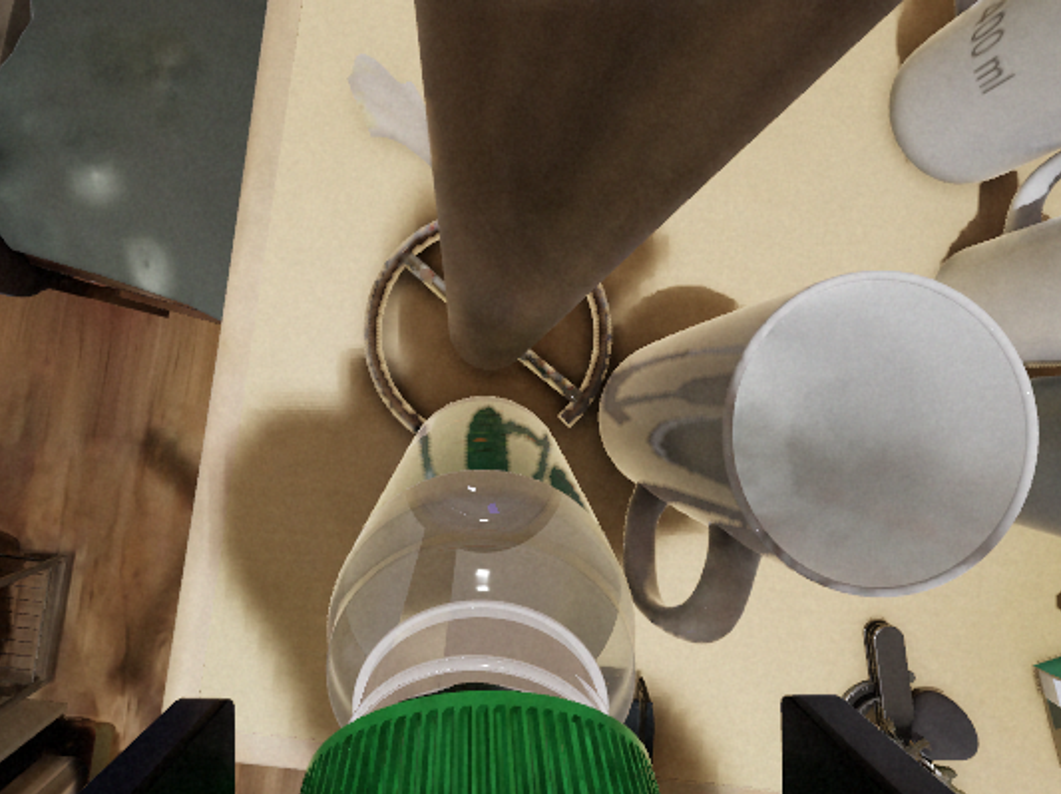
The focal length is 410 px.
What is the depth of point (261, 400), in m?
0.224
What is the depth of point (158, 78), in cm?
50.7
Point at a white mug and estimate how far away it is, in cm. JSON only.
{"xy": [880, 391], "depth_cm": 14.9}
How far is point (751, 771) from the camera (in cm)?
23.4
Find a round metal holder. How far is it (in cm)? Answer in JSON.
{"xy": [428, 275], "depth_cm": 21.6}
